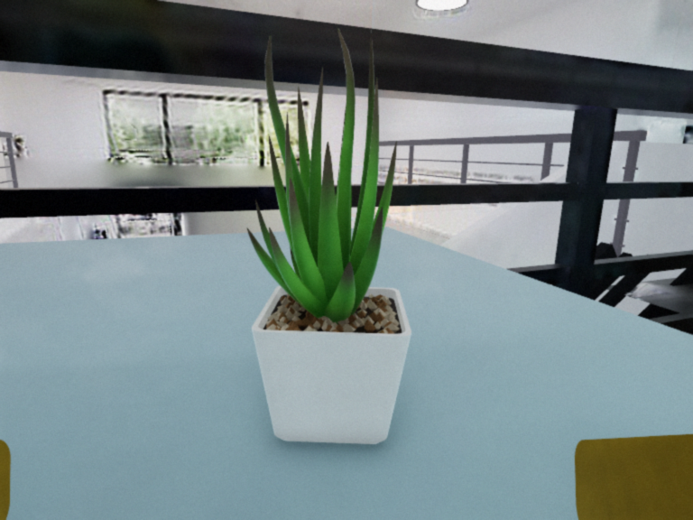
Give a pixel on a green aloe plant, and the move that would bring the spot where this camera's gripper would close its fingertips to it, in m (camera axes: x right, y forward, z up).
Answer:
[307,323], offset (-0.004, 0.074, 0.015)

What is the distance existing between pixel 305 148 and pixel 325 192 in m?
0.04

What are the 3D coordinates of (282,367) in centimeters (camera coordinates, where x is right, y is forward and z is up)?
(-2.0, 14.2, -3.5)

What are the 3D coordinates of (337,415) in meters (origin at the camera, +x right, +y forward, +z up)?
(-0.003, 0.148, -0.052)

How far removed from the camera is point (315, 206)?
145 mm

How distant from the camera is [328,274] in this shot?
0.471 ft

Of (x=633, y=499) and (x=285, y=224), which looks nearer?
(x=633, y=499)

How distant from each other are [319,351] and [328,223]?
0.133ft

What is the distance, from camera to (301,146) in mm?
169

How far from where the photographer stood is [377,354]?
139mm

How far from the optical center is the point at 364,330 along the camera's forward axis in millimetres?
149

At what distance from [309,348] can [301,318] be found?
0.071ft

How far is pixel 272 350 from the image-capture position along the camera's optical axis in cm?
14.0

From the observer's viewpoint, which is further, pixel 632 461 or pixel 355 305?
pixel 355 305

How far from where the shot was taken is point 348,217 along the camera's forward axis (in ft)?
0.51

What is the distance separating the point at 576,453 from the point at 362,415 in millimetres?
82

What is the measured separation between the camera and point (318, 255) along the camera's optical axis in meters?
0.14

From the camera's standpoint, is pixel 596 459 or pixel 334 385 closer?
pixel 596 459
